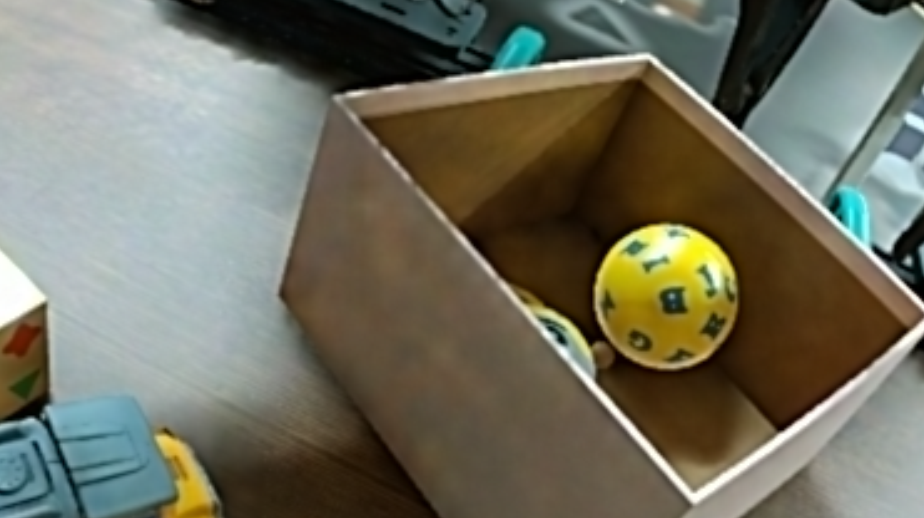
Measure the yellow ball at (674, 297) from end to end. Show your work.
Real size ≈ 6.3 cm
Edges: (595, 297), (736, 297)
Size in the image = 736 − 595 = 141 px
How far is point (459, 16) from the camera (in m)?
0.50
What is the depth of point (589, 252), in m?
0.46
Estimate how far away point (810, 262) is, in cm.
37.0
